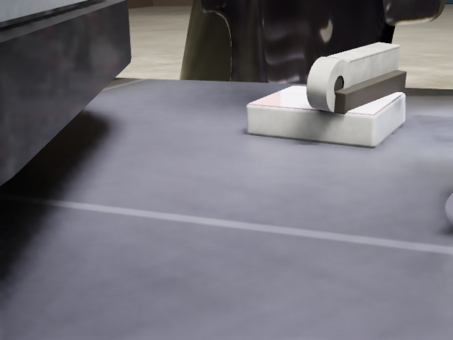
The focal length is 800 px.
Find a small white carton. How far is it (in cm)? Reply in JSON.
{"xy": [292, 122], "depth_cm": 51.2}
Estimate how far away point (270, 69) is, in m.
1.095
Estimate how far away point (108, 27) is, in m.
0.436
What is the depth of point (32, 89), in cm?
26.9
